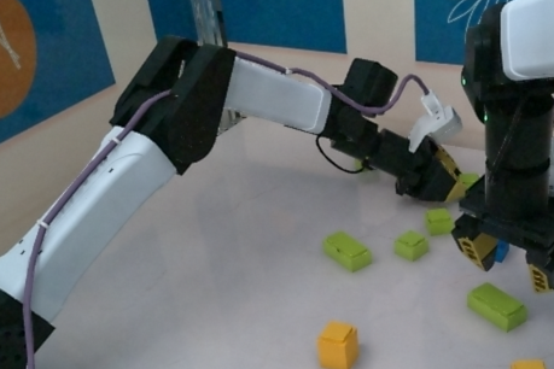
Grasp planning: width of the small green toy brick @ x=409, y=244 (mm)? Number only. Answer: 42
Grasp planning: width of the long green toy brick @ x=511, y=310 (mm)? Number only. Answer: 37
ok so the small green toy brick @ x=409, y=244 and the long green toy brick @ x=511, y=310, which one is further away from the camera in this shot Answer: small green toy brick
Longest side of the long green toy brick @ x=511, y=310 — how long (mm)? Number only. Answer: 68
